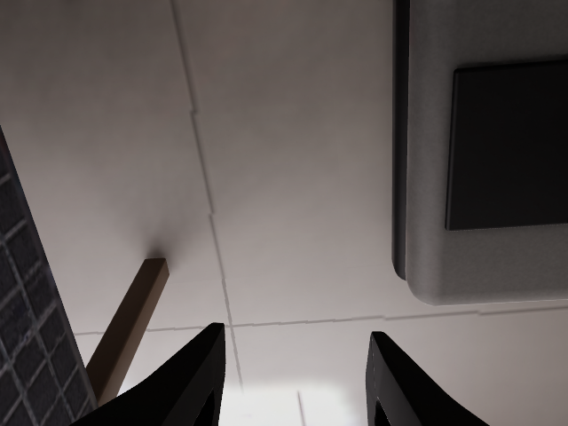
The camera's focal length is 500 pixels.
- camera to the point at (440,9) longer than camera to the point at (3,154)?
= Yes
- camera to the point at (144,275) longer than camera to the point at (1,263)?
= Yes
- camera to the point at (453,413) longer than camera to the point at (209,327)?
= No
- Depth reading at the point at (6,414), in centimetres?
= 36.7
